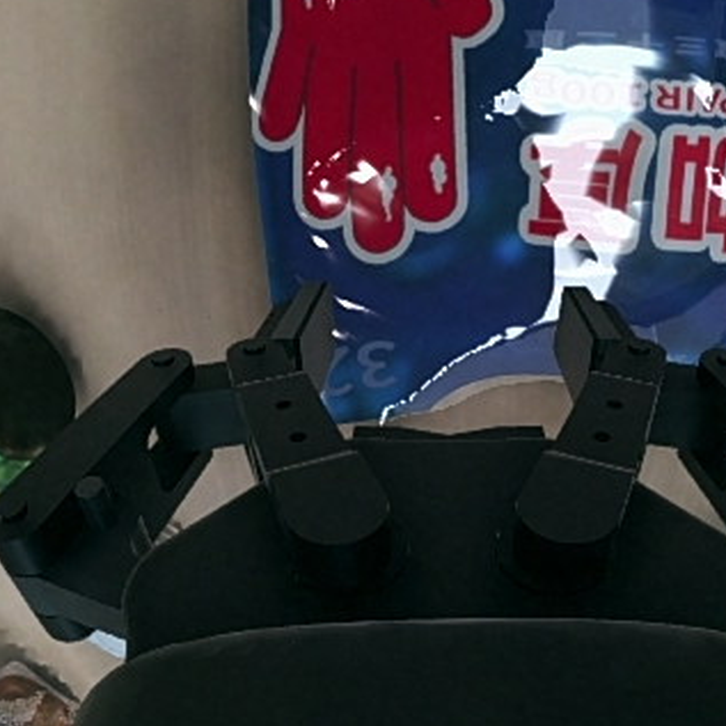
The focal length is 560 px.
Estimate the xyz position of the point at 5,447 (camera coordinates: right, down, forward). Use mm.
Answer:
(-103, 28, 140)

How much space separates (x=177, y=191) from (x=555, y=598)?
5.66 inches

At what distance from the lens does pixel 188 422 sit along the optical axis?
4.45 inches

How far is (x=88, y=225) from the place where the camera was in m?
0.162

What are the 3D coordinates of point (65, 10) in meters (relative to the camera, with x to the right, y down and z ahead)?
(-0.097, -0.103, 0.133)

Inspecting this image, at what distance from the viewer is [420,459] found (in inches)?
3.28

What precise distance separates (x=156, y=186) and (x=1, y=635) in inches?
12.81

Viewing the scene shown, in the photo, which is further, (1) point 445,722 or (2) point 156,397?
(2) point 156,397

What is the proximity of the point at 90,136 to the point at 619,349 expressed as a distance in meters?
0.158

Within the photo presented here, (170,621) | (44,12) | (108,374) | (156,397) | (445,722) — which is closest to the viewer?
(445,722)

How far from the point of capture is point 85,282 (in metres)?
0.171

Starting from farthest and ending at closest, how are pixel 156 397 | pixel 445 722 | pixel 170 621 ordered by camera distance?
pixel 156 397
pixel 170 621
pixel 445 722

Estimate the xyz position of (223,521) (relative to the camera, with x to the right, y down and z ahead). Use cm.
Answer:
(-1.9, 2.2, 7.4)

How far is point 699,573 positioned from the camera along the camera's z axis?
0.057 meters

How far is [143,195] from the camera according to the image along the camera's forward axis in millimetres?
156

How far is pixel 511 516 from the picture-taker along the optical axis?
0.233 ft

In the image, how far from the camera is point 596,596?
5.8 centimetres

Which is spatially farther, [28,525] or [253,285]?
[253,285]

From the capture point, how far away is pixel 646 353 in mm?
102

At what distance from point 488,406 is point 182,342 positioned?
9.8 cm

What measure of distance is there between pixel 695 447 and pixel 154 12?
178mm

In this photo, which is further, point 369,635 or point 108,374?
point 108,374
